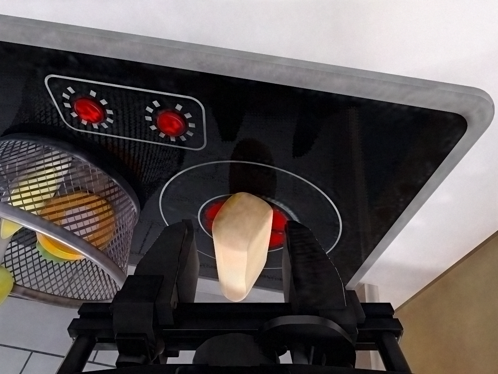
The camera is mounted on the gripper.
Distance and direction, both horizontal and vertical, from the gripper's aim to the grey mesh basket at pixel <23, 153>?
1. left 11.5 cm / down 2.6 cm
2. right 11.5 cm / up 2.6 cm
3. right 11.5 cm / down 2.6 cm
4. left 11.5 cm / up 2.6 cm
4
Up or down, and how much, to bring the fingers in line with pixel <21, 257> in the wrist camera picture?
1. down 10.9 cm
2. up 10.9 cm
1
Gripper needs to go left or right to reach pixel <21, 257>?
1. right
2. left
2
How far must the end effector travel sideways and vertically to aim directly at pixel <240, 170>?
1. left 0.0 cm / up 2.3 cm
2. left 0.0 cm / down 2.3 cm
1
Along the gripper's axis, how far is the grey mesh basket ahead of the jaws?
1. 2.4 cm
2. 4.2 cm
2
